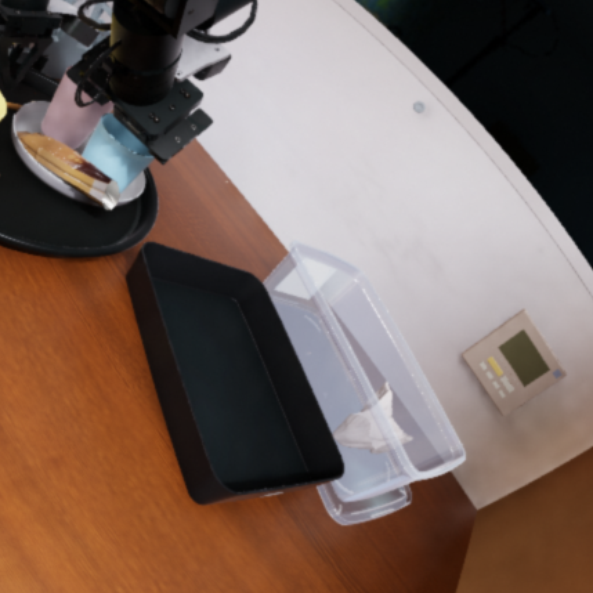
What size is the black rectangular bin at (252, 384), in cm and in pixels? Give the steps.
Physical size ≈ 26.9 cm
Opposite edges: (191, 254), (271, 494)
Size in pixels = √((271 − 191)² + (494 − 254)²) = 253 px
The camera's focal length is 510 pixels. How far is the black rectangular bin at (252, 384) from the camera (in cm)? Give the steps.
Depth = focal length × physical size ÷ size in pixels = 510 × 26.9 ÷ 253 = 54.2 cm
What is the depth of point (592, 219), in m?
0.65
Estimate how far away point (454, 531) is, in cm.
68.9
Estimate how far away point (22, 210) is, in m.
0.45
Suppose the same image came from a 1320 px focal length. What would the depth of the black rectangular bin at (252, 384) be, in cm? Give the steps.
Depth = focal length × physical size ÷ size in pixels = 1320 × 26.9 ÷ 253 = 140.3 cm
